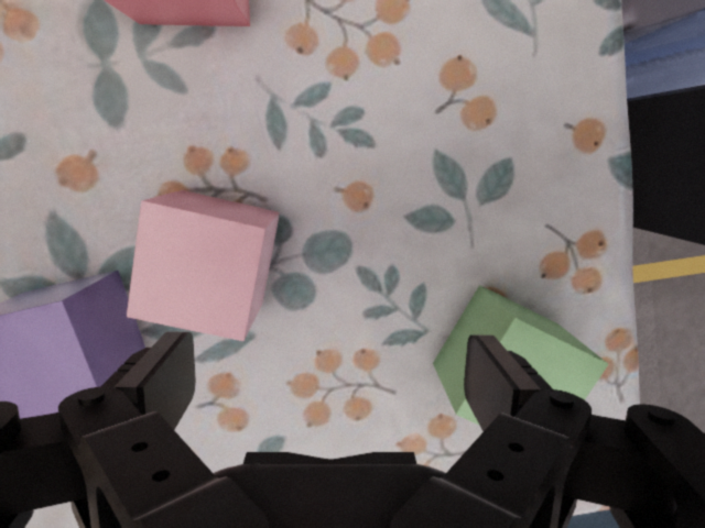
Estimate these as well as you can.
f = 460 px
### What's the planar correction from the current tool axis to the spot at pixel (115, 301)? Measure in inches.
5.9 in to the left, 1.4 in down

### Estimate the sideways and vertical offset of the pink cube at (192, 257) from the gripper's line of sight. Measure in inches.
3.1 in to the left, 0.3 in up

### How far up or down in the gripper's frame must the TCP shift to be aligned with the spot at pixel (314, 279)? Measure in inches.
1.0 in down

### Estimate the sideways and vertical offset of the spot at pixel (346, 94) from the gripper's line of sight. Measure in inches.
0.4 in to the right, 4.0 in up

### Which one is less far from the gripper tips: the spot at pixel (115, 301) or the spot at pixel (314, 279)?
the spot at pixel (314, 279)

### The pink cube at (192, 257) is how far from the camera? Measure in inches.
10.2 in

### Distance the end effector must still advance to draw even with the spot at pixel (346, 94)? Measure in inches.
7.3 in

